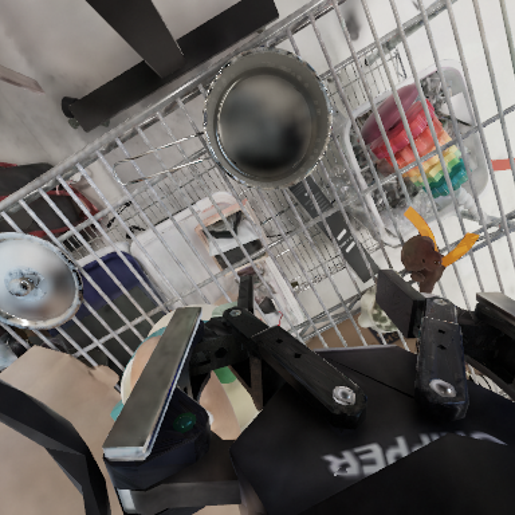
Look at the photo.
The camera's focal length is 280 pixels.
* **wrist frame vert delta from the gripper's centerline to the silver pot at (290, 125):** 9.6 cm up
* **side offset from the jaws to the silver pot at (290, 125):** 0.4 cm left
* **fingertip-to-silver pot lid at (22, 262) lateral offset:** 24.4 cm left
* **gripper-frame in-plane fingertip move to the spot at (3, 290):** 26.7 cm left, then 4.4 cm down
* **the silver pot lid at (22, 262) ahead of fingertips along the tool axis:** 8.5 cm
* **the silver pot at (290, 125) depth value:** 23.3 cm
